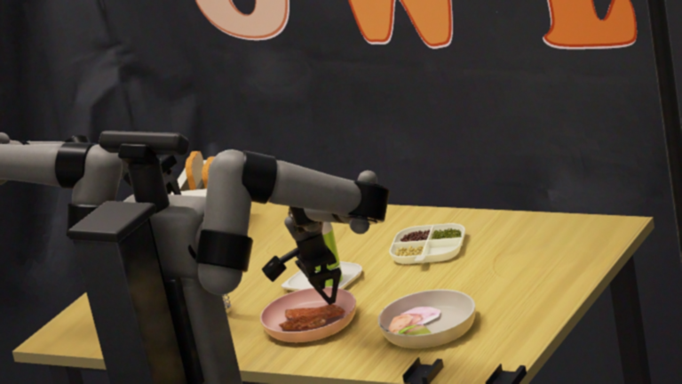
range to the bowl seen at column 452, row 302: 423 centimeters
depth of the pale pink food slice seen at column 432, row 313: 421 centimeters
the white divided tray seen at column 446, row 249 or pixel column 96, row 313 farther away: the white divided tray seen at column 446, row 249
depth of pixel column 210, row 335: 384 centimeters
pixel column 442, row 383 camera depth: 395 centimeters
